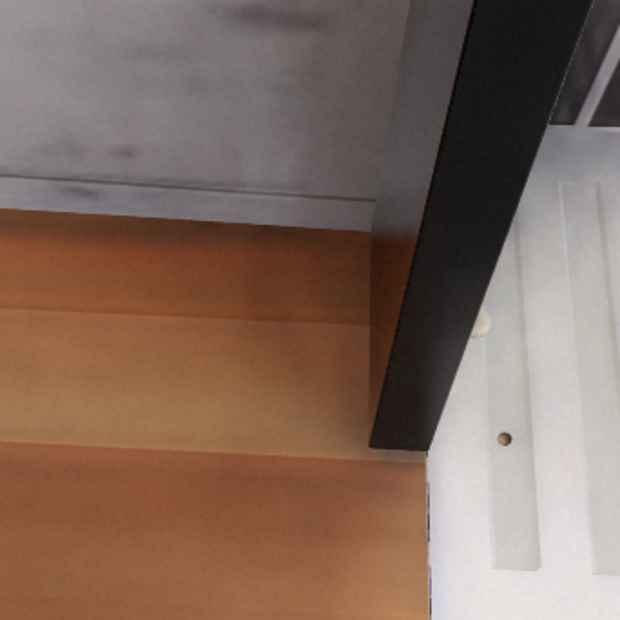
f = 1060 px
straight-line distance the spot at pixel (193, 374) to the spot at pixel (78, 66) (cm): 6.7
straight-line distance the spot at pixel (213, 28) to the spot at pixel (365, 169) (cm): 4.9
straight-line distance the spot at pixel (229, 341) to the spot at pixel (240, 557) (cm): 4.6
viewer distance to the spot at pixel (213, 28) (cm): 18.2
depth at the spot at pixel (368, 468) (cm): 21.4
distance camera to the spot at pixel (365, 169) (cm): 21.8
